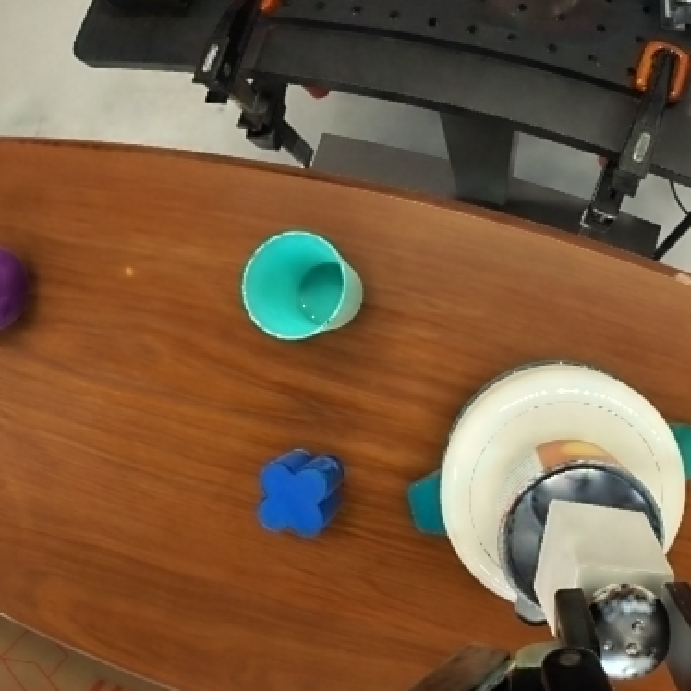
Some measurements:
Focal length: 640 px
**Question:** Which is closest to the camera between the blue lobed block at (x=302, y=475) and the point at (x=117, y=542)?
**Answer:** the blue lobed block at (x=302, y=475)

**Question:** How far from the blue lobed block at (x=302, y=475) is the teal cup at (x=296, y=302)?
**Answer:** roughly 9.6cm

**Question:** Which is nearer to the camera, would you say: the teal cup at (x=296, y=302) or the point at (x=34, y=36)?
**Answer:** the teal cup at (x=296, y=302)

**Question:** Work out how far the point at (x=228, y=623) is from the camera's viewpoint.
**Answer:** roughly 37.2cm

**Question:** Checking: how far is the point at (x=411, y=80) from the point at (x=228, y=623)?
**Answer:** roughly 36.2cm

